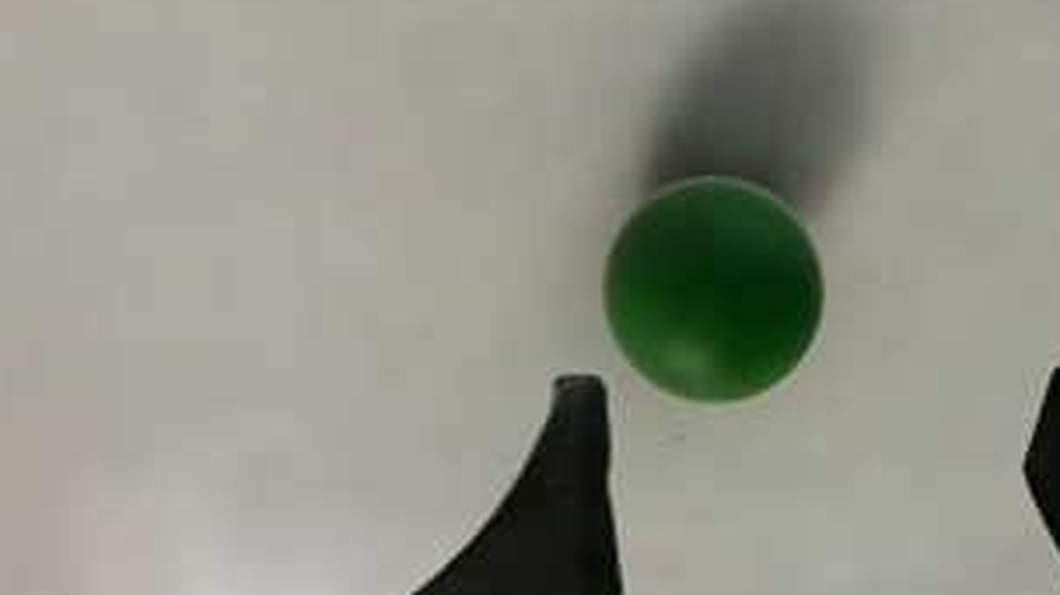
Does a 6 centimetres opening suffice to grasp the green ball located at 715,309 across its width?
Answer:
yes
